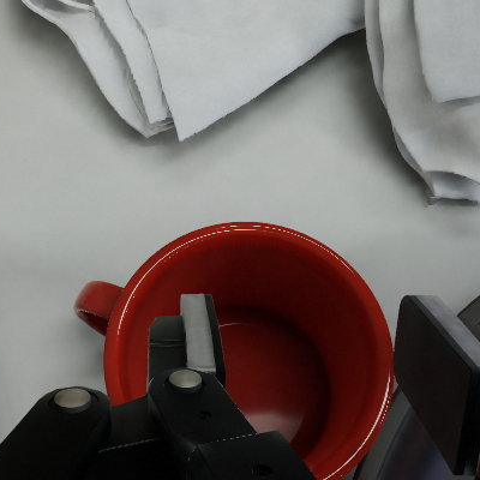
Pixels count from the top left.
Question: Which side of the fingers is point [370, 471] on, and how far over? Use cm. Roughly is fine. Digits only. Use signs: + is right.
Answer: 4

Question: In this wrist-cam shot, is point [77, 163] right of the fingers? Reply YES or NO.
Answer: NO

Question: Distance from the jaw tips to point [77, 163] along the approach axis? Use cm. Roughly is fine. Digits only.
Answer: 19

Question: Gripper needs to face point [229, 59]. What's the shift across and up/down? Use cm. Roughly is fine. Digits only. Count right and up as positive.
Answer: 0, 4

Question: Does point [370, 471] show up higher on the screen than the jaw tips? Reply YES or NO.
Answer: NO

